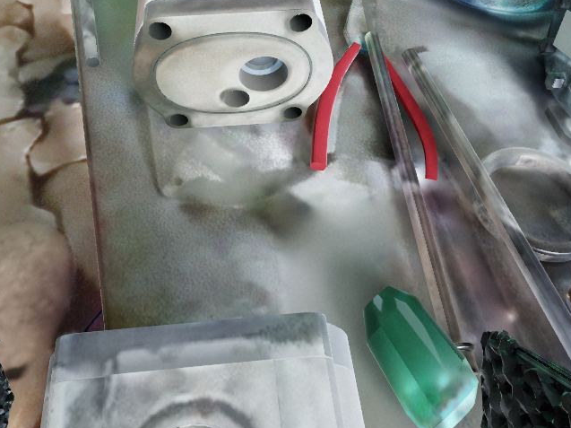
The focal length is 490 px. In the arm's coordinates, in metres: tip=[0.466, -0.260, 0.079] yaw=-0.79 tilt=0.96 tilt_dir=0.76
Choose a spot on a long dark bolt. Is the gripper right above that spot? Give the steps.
Long dark bolt: at (374, 49)
Spot straight below the gripper: (239, 400)
Error right in the picture ≈ 0.086 m
Error up in the picture ≈ 0.202 m
Picture right, in the arm's axes = (cos(yaw), sin(yaw)) = (cos(-0.79), sin(-0.79)) = (0.704, -0.710)
Picture up, in the arm's axes = (-sin(yaw), cos(yaw)) = (0.710, 0.704)
Move = error right * picture right + error up * picture up = 0.086 * (0.704, -0.710) + 0.202 * (0.710, 0.704) = (0.204, 0.081) m
New position = tip + move = (0.466, -0.260) + (0.204, 0.081) = (0.670, -0.179) m
Length of the move = sqrt(0.204^2 + 0.081^2) = 0.219 m
Lined up (within 0.02 m)? 0.219 >= 0.02, so no
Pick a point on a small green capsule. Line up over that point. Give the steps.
Small green capsule: at (444, 393)
Spot straight below the gripper: (239, 400)
Error right in the picture ≈ 0.074 m
Error up in the picture ≈ 0.008 m
Picture right, in the arm's axes = (cos(yaw), sin(yaw)) = (cos(-0.79), sin(-0.79)) = (0.704, -0.710)
Picture up, in the arm's axes = (-sin(yaw), cos(yaw)) = (0.710, 0.704)
Move = error right * picture right + error up * picture up = 0.074 * (0.704, -0.710) + 0.008 * (0.710, 0.704) = (0.058, -0.047) m
New position = tip + move = (0.466, -0.260) + (0.058, -0.047) = (0.524, -0.307) m
Length of the move = sqrt(0.058^2 + (-0.047)^2) = 0.075 m
Lined up to begin with (within 0.02 m)? 0.075 >= 0.02, so no
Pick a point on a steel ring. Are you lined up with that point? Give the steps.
Steel ring: at (520, 155)
Spot straight below the gripper: (239, 400)
Error right in the picture ≈ 0.151 m
Error up in the picture ≈ 0.124 m
Picture right, in the arm's axes = (cos(yaw), sin(yaw)) = (cos(-0.79), sin(-0.79)) = (0.704, -0.710)
Picture up, in the arm's axes = (-sin(yaw), cos(yaw)) = (0.710, 0.704)
Move = error right * picture right + error up * picture up = 0.151 * (0.704, -0.710) + 0.124 * (0.710, 0.704) = (0.194, -0.020) m
New position = tip + move = (0.466, -0.260) + (0.194, -0.020) = (0.660, -0.280) m
Length of the move = sqrt(0.194^2 + (-0.020)^2) = 0.195 m
Lined up (within 0.02 m)? 0.195 >= 0.02, so no
